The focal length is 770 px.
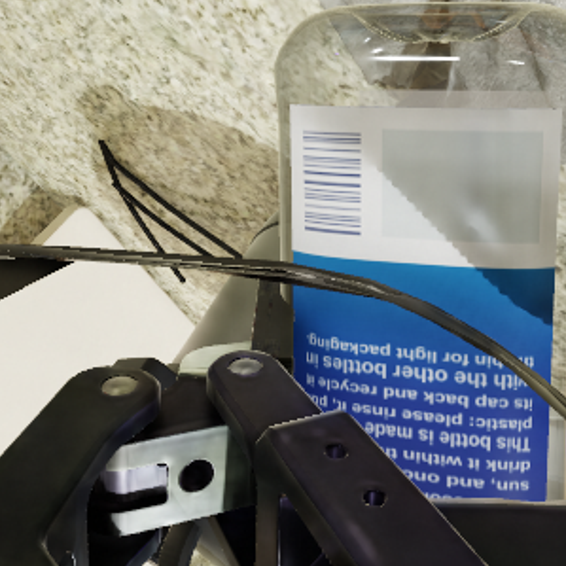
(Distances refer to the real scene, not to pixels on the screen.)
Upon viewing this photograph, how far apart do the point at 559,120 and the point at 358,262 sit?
0.04 metres

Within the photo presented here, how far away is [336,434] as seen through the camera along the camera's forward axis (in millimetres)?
99

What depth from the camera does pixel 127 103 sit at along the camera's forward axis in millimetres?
656

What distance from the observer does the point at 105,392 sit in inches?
4.53

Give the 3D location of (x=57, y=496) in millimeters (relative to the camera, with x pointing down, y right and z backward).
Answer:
(24, -25, -94)

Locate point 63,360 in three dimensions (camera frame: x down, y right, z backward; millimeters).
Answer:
(81, -238, -873)

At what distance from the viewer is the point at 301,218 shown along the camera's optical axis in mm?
141

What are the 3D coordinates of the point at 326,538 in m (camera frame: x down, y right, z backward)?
(0.026, 0.005, -0.086)

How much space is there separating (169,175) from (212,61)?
0.614 ft

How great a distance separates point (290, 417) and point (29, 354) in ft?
2.58

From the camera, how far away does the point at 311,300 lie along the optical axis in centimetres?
14.4

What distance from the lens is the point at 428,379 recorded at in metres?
0.14

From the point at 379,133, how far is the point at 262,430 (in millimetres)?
54

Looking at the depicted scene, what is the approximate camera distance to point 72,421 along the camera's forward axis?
10.8cm

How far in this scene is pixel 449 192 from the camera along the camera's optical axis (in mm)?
129

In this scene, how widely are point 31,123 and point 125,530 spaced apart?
0.73m

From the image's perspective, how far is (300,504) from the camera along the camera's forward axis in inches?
3.62
